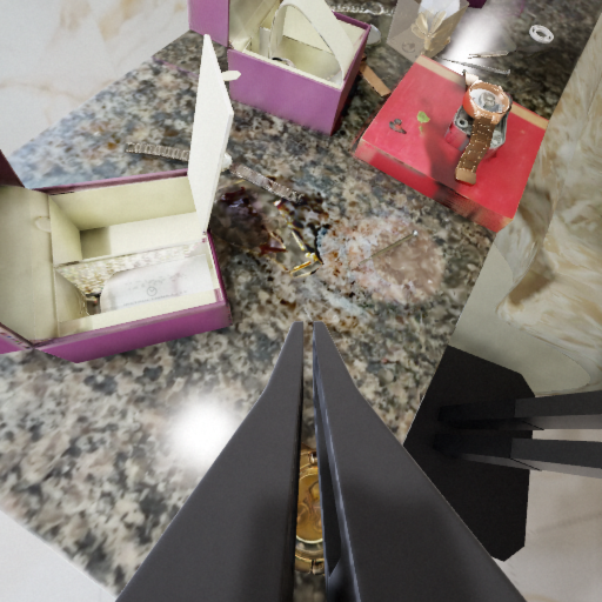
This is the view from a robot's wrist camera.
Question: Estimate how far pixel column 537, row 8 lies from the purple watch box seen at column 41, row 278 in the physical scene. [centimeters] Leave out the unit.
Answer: 71.6

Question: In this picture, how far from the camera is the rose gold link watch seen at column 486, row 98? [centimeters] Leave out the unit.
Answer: 30.8

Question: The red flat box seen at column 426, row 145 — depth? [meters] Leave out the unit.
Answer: 0.318

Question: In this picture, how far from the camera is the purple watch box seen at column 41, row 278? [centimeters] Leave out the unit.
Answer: 19.4

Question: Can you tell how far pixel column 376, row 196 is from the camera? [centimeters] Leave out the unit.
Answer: 31.5

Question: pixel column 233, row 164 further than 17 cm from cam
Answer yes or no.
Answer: Yes.

